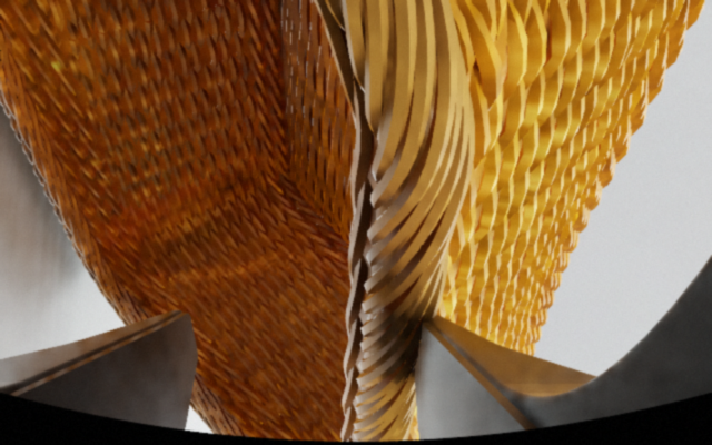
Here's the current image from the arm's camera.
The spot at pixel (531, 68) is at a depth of 111mm.
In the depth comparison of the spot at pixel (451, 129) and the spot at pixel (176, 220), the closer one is the spot at pixel (451, 129).
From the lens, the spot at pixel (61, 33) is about 269mm away.
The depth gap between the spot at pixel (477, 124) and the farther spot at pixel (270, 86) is 214mm.
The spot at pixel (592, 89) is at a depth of 136mm.
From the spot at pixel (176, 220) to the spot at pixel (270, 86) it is 82mm.
